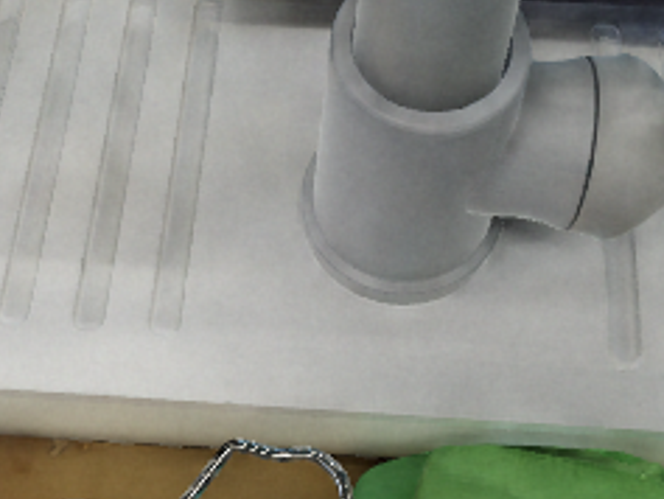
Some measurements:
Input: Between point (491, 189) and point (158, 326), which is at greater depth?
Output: point (158, 326)
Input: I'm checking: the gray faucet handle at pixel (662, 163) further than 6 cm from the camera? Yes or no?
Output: yes
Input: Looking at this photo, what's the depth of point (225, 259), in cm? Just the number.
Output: 21.1
